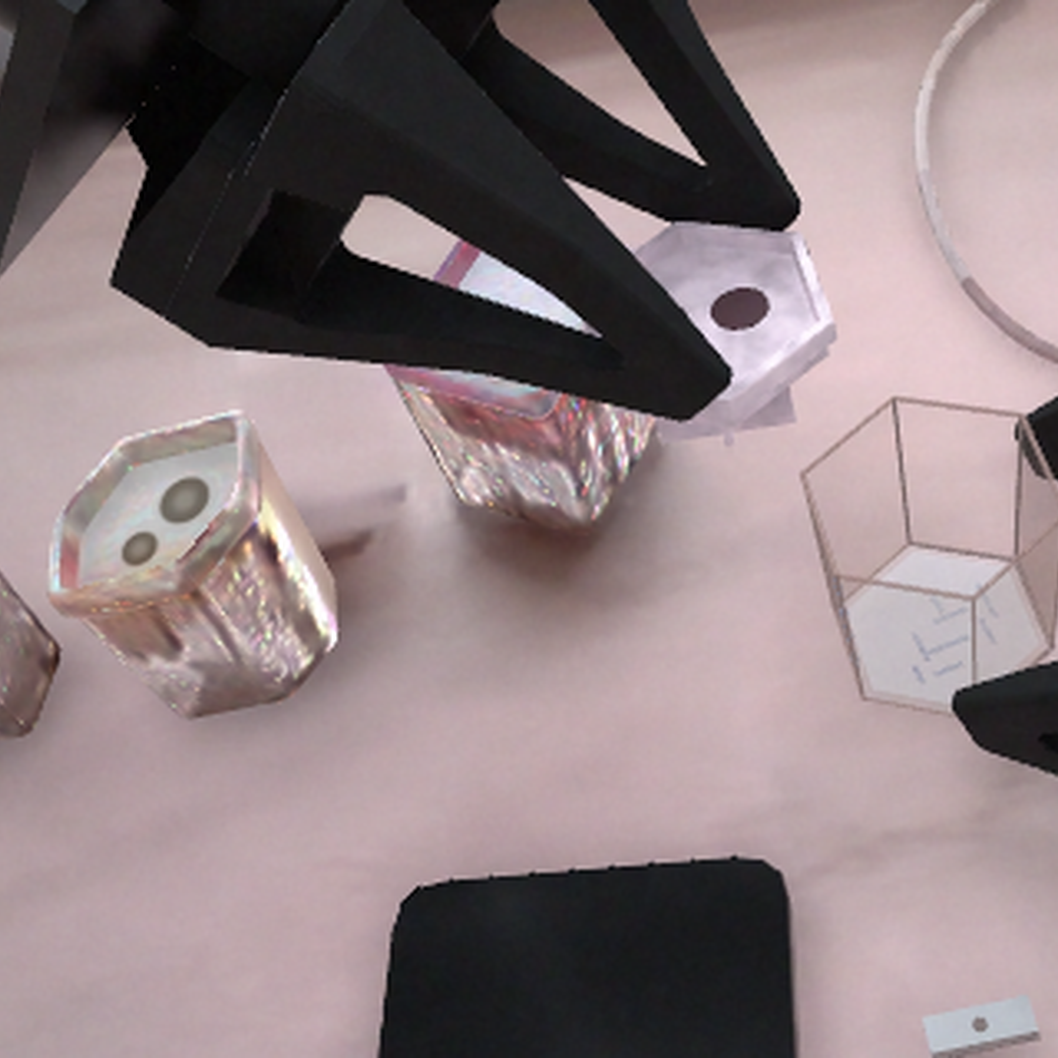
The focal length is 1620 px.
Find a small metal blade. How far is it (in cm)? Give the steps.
Location: (950, 1039)
Edge pixels: (929, 1039), (1034, 1017)
Span in the image = √((1034 - 929)² + (1039 - 1017)²) = 107 px
Actual span ≈ 1.8 cm
Depth = focal length × actual span / span in the image = 1620 × 1.8 / 107 = 27.3 cm
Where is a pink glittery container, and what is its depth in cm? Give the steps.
Location: (517, 451)
Edge pixels: (416, 425), (627, 478)
Span in the image = √((627 - 416)² + (478 - 425)²) = 218 px
Actual span ≈ 4.6 cm
Depth = focal length × actual span / span in the image = 1620 × 4.6 / 218 = 34.2 cm
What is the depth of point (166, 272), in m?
0.23
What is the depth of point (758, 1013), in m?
0.27
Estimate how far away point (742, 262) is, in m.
0.27
